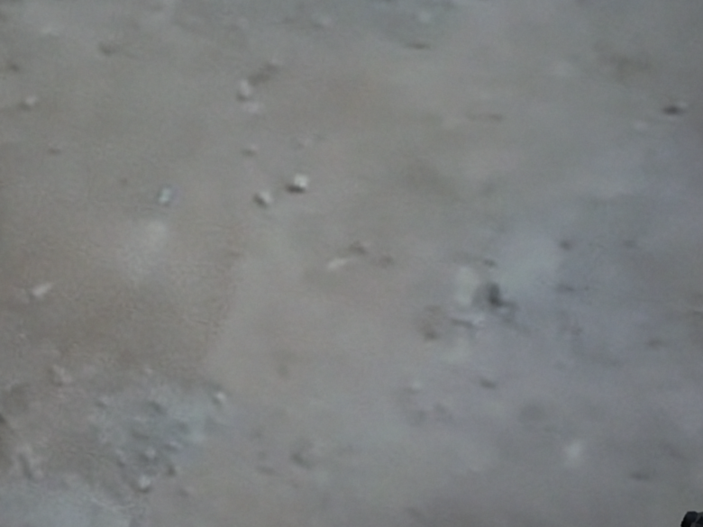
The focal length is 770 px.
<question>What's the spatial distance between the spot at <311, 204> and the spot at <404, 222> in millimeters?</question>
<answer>43</answer>
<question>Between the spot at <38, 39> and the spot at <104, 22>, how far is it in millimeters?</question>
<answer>31</answer>
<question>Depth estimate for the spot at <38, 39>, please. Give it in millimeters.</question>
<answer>345</answer>
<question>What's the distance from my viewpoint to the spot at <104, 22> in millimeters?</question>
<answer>346</answer>
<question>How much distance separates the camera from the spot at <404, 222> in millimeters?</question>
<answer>351</answer>
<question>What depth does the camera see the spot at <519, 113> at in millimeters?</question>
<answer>350</answer>
